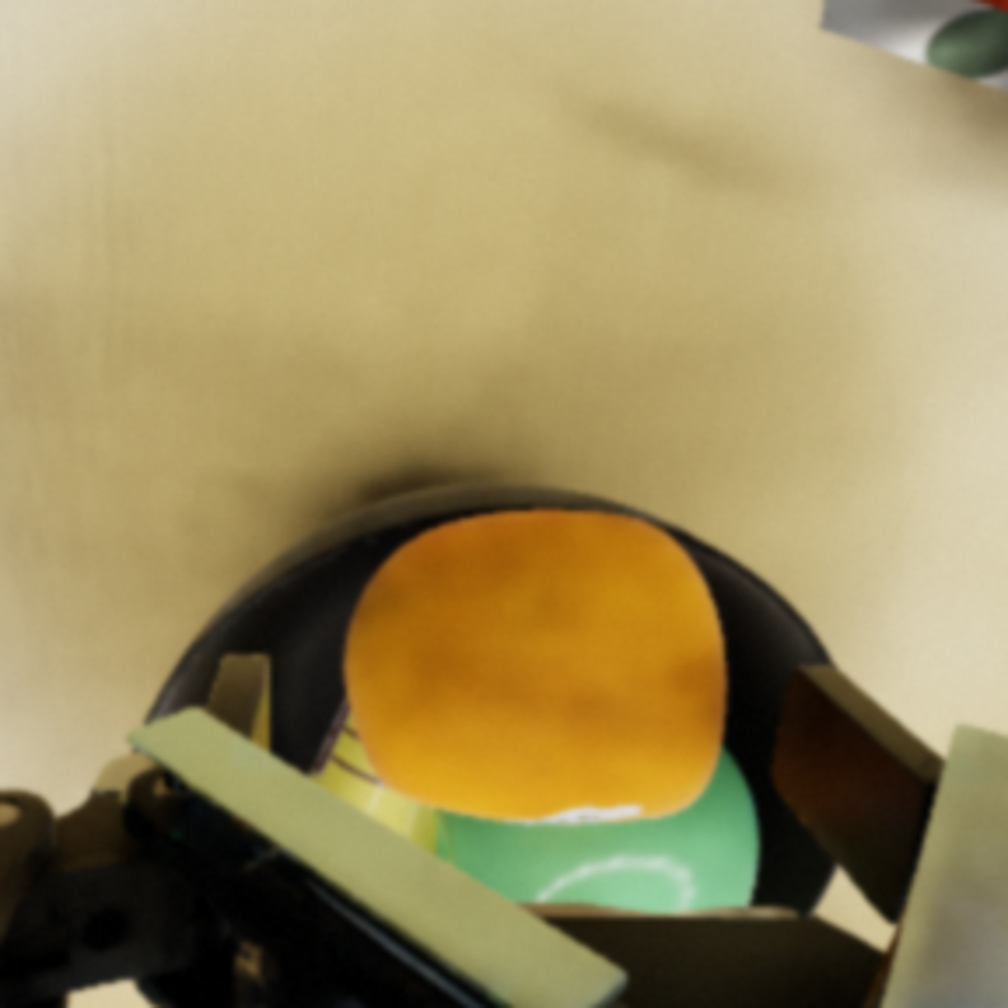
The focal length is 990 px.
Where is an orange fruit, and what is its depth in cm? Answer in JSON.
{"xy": [593, 694], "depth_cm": 15.7}
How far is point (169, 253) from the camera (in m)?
0.233
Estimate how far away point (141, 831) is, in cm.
10.8
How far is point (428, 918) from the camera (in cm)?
8.0
